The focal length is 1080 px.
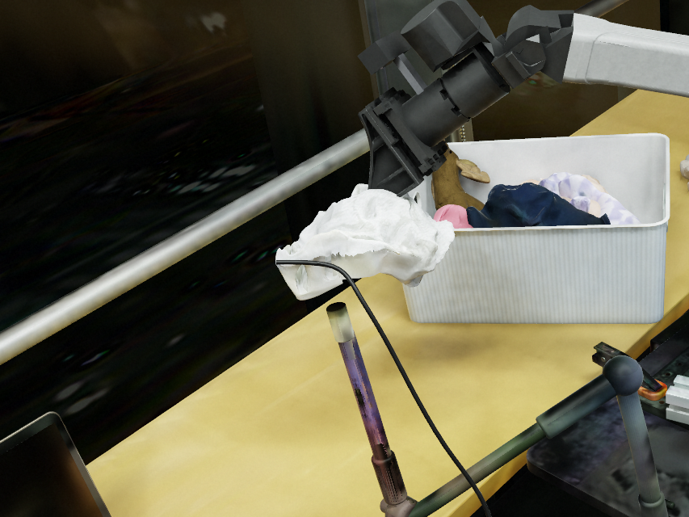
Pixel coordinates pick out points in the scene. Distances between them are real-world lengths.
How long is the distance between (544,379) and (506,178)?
42.1cm

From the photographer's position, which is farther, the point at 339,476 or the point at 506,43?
the point at 339,476

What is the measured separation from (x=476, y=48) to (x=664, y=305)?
0.586 metres

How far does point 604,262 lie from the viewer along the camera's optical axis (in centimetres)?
144.6

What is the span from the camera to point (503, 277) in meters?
1.499

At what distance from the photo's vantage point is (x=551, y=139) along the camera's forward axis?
1.676 meters

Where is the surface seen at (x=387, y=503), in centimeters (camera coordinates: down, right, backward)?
(23.1, 4.0, -101.9)

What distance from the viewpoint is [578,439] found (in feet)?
4.206

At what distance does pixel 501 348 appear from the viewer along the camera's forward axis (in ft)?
4.898

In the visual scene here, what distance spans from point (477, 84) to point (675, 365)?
48.1 centimetres

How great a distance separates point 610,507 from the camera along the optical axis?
46.49 inches

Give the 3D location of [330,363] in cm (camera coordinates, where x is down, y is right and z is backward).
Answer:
(14.9, -1.9, -152.9)

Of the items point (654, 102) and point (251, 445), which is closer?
point (251, 445)

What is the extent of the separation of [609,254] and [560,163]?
0.291 metres

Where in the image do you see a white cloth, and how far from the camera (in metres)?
(350,232), 1.144 metres

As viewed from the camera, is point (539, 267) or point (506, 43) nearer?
point (506, 43)

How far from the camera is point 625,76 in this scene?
1.087m

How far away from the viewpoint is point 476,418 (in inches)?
53.94
